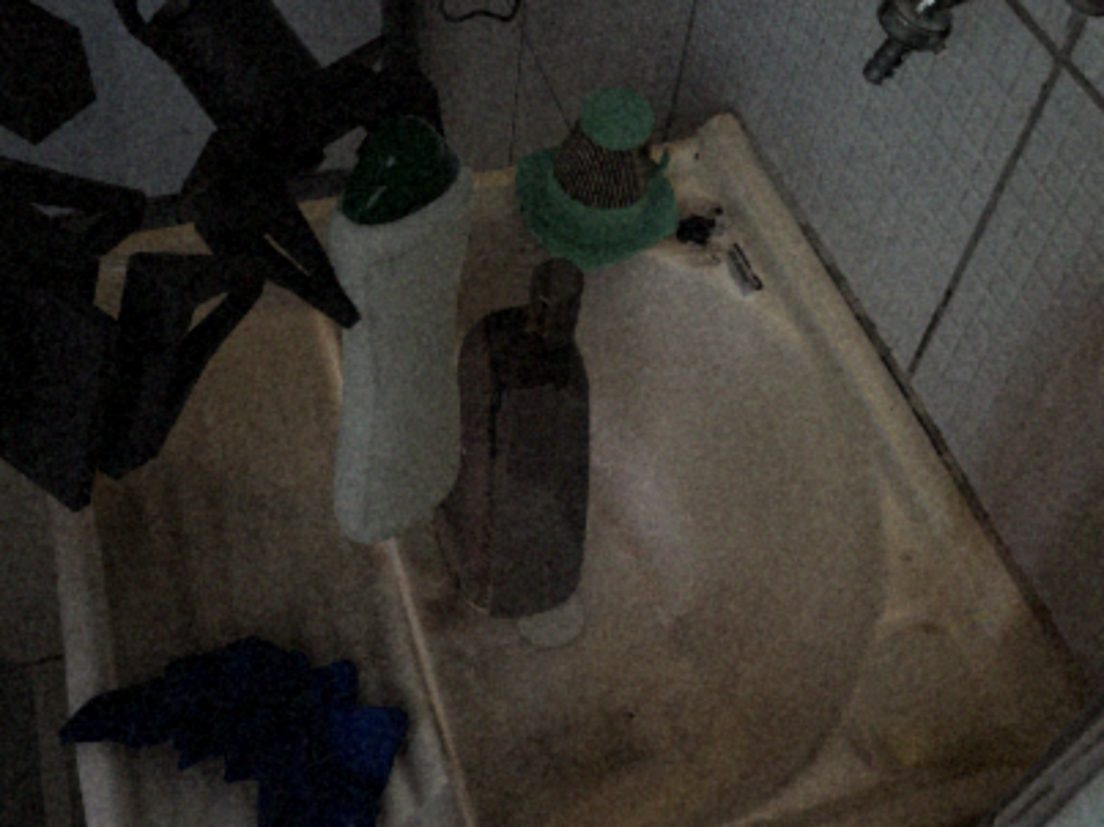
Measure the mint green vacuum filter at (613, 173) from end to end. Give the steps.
Physical span ~ 11.2 cm
Opposite edges: (520, 211), (668, 152)
Span in pixels = sqrt((668 - 520)**2 + (211 - 152)**2) = 159 px
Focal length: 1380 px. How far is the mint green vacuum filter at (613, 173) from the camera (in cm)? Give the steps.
Distance from the camera = focal length * physical span / span in pixels = 1380 * 11.2 / 159 = 97.2 cm
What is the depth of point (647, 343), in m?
1.002
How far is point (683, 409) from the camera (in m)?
1.008
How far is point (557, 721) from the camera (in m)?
0.935
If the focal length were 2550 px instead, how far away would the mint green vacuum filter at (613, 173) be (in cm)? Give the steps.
Distance from the camera = focal length * physical span / span in pixels = 2550 * 11.2 / 159 = 179.6 cm
